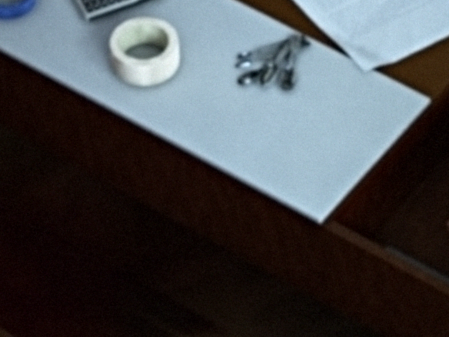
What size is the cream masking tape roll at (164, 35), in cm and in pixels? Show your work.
Physical size ~ 10.5 cm
Edge pixels: (110, 53), (178, 49)
Size in pixels = sqrt((178 - 110)**2 + (53 - 49)**2) = 68 px
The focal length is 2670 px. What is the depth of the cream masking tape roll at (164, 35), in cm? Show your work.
Distance = focal length * physical size / size in pixels = 2670 * 10.5 / 68 = 412.3 cm
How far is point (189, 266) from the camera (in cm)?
450.6
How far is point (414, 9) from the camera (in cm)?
428.2
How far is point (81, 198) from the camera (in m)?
4.613
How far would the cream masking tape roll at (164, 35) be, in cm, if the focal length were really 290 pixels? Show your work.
Distance = focal length * physical size / size in pixels = 290 * 10.5 / 68 = 44.8 cm
